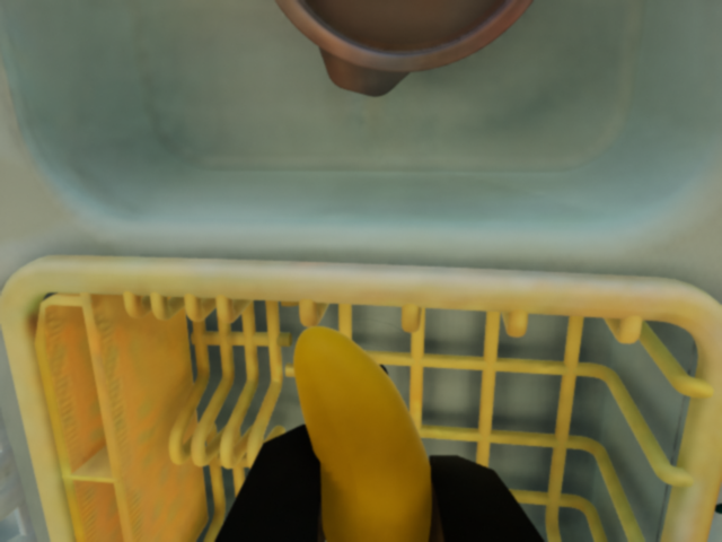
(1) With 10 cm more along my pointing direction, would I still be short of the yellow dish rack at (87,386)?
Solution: No.
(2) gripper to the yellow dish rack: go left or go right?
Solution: Left.
